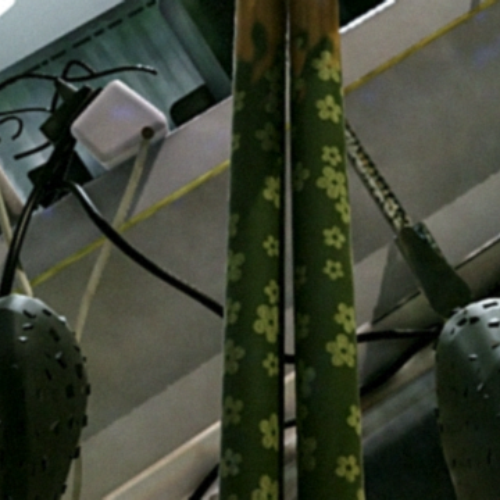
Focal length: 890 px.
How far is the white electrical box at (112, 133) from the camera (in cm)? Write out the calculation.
Real size ≈ 5.5 cm
Edge pixels: (91, 155), (145, 101)
Size in the image = sqrt((145 - 91)^2 + (155 - 101)^2) = 76 px
Distance from the camera = focal length * real size / size in the image = 890 * 5.5 / 76 = 64.4 cm
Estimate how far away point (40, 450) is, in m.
0.080
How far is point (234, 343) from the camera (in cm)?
11.0
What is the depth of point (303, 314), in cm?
11.0
